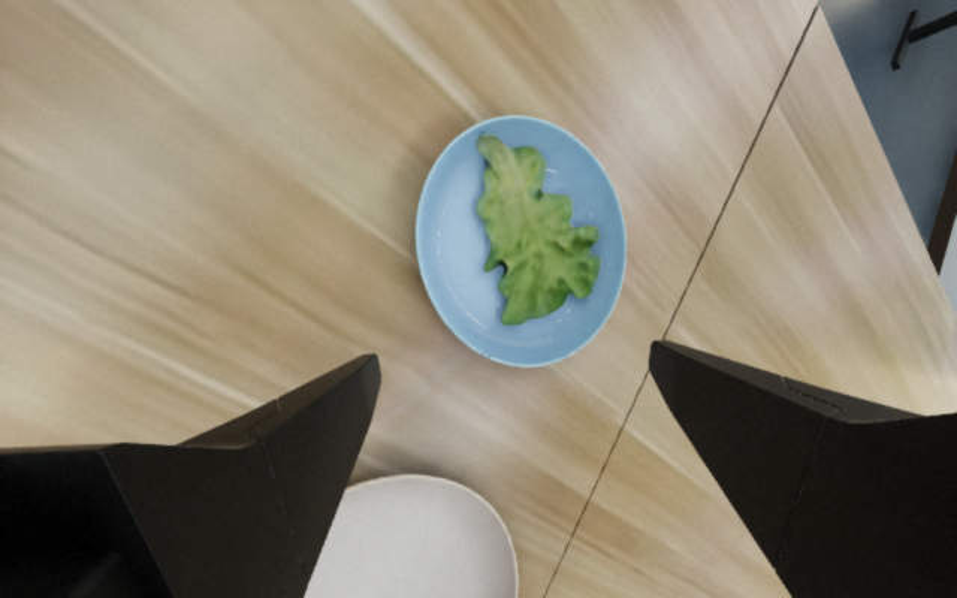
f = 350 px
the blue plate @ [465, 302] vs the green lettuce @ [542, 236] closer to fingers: the blue plate
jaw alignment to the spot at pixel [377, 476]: 0.086 metres left, then 0.151 metres down
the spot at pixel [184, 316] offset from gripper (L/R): 0.186 metres left
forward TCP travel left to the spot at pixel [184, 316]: 0.092 metres
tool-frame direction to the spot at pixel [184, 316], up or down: down
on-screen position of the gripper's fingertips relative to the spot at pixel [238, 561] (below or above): above
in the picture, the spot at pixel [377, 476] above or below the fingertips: below
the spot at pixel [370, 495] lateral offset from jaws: 0.089 metres left
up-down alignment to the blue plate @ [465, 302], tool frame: 0.038 metres down
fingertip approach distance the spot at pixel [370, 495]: 0.089 metres
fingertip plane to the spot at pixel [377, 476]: 0.100 metres
